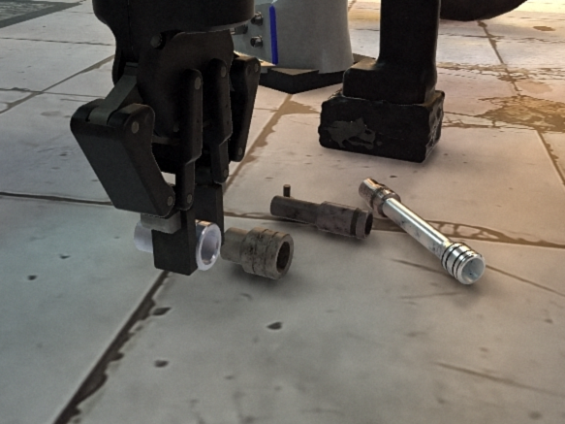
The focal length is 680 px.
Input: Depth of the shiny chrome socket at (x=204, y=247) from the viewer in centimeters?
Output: About 38.1 cm.
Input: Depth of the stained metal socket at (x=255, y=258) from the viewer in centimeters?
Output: About 44.2 cm.
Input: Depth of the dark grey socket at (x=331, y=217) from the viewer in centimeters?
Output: About 50.6 cm.
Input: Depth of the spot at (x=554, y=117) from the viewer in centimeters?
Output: About 81.7 cm.
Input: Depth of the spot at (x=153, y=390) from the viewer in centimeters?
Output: About 35.2 cm.
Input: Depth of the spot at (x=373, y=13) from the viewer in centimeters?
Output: About 155.6 cm.
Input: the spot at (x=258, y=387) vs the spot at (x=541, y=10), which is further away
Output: The spot at (x=541, y=10) is further away.
